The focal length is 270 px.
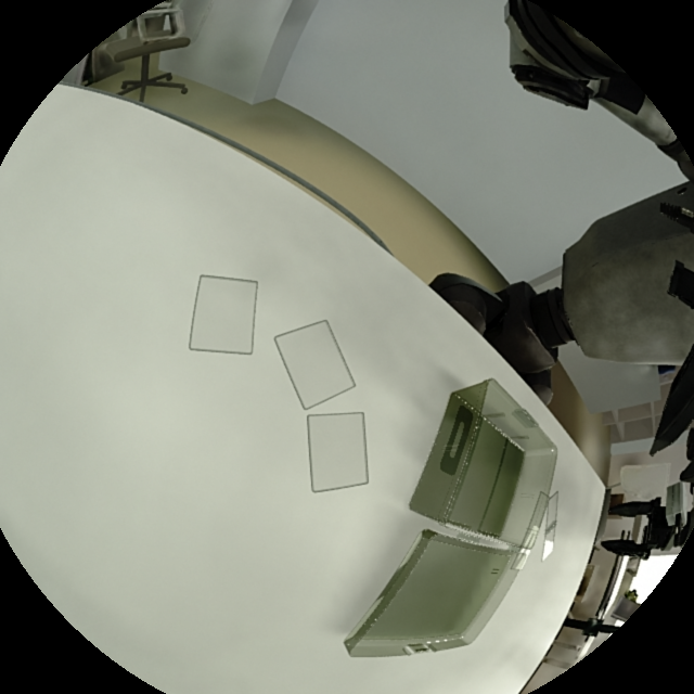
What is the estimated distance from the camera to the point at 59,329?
0.332ft

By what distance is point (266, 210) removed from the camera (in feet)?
0.62

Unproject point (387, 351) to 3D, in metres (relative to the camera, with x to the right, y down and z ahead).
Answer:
(0.031, 0.004, 0.204)

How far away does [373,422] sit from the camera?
0.18m

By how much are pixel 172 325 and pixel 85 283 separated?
3.09 inches

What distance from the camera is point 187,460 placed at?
0.12 meters

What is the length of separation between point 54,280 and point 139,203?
0.09 metres

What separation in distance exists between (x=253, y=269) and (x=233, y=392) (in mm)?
84

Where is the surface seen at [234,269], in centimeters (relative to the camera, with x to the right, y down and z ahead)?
(-7.6, -5.3, 16.7)

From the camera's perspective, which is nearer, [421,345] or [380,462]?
[380,462]

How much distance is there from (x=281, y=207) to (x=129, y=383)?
6.75 inches

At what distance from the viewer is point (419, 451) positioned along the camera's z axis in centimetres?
19.3

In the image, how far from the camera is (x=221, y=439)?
5.42 inches

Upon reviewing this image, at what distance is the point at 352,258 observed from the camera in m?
0.21

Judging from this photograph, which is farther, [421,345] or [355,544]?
[421,345]

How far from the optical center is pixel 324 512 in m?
0.15
